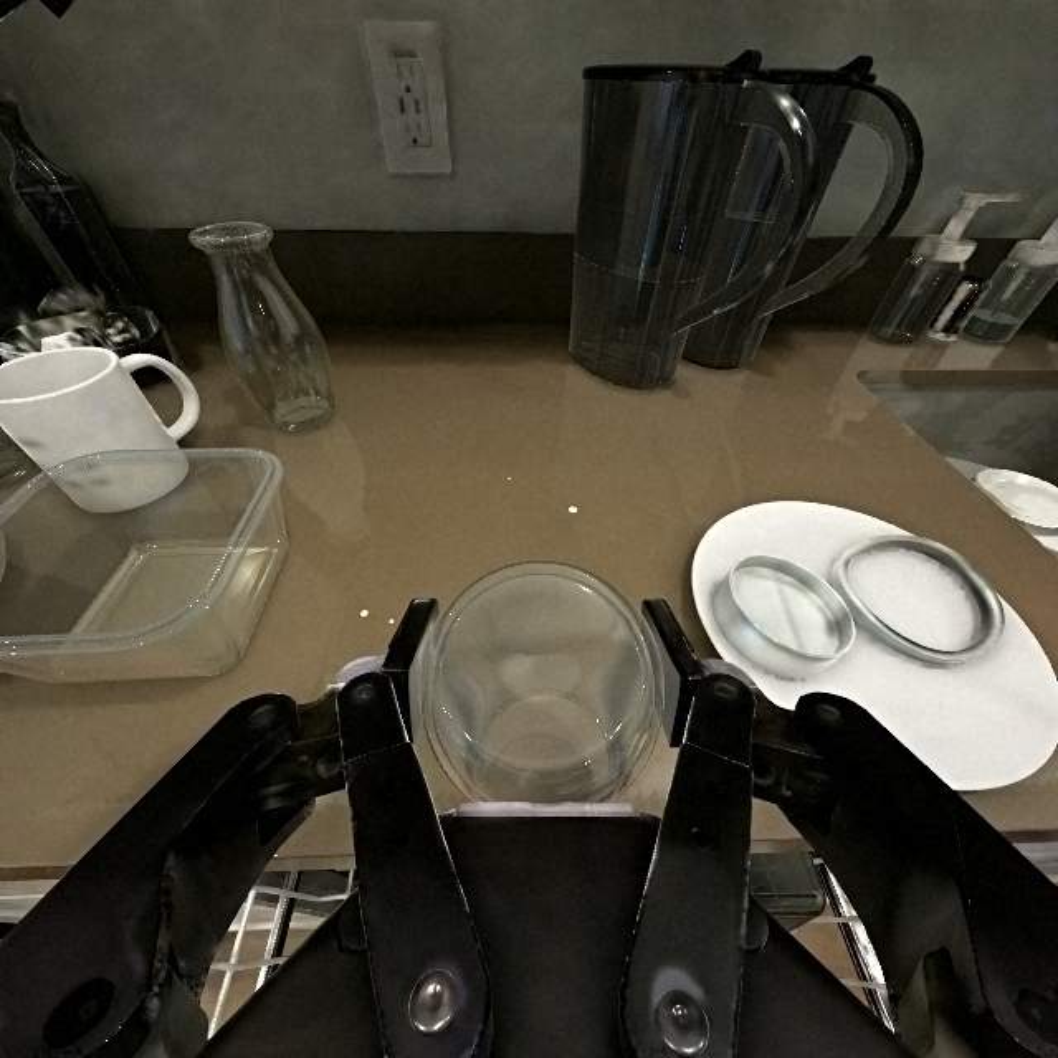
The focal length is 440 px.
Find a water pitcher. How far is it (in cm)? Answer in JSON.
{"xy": [655, 156], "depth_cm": 35.6}
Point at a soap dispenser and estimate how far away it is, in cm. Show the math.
Location: (997, 308)
Endpoints: (998, 267), (1041, 299)
Size in pixels = √((1041 − 998)² + (299 − 267)²) = 54 px
Actual size ≈ 6.6 cm
Depth = focal length × actual size / size in pixels = 440 × 6.6 / 54 = 53.8 cm
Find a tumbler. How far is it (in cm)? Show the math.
Location: (551, 710)
Endpoints: (418, 681), (664, 681)
Size in pixels = 664 − 418 = 246 px
Actual size ≈ 5.9 cm
Depth = focal length × actual size / size in pixels = 440 × 5.9 / 246 = 10.6 cm
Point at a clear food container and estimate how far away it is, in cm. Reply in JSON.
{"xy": [185, 526], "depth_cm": 31.5}
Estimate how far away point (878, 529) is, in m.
0.328
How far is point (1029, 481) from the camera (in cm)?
51.8
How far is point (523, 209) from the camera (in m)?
0.550
